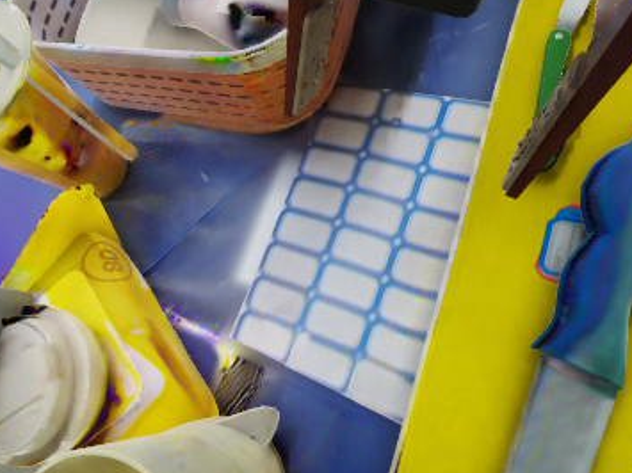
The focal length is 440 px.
1. Distance of the white round container at (29, 363) from the lens?
A) 13 cm
B) 35 cm
C) 21 cm
D) 56 cm
C) 21 cm
2. Distance of the surface at (97, 335) from the lens?
A) 47 cm
B) 25 cm
B) 25 cm
3. Distance of the knife at (599, 276) from the lens?
A) 6 cm
B) 21 cm
C) 39 cm
D) 11 cm
B) 21 cm
4. Distance of the surface at (0, 66) from the lens?
A) 8 cm
B) 32 cm
C) 20 cm
D) 12 cm
C) 20 cm
5. Distance of the surface at (319, 207) from the lens?
A) 30 cm
B) 136 cm
C) 63 cm
A) 30 cm
6. Distance of the surface at (618, 409) from the lens?
A) 38 cm
B) 21 cm
B) 21 cm
